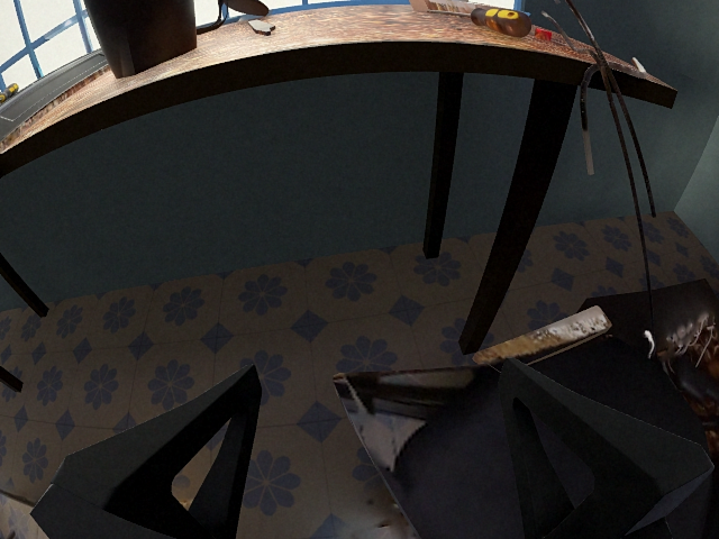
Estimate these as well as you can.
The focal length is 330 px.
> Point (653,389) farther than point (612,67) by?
12.3 centimetres more distance.
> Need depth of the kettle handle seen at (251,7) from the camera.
Depth: 55.8 centimetres.
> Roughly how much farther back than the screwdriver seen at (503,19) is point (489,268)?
By about 46.6 centimetres.
